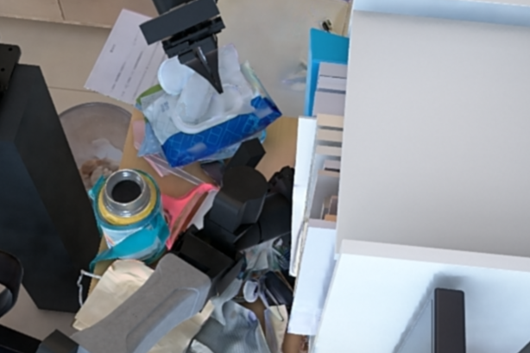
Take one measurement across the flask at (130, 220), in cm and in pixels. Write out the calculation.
Real span ≈ 8.6 cm
Edges: (97, 221), (164, 220)
Span in the image = √((164 − 97)² + (221 − 220)²) = 67 px
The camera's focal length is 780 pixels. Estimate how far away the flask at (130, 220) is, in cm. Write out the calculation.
Depth = focal length × real span / span in the image = 780 × 8.6 / 67 = 100.1 cm
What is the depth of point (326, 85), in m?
0.760
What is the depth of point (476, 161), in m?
0.672
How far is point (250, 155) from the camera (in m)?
1.027
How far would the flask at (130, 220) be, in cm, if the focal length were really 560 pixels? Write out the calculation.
Depth = focal length × real span / span in the image = 560 × 8.6 / 67 = 71.9 cm
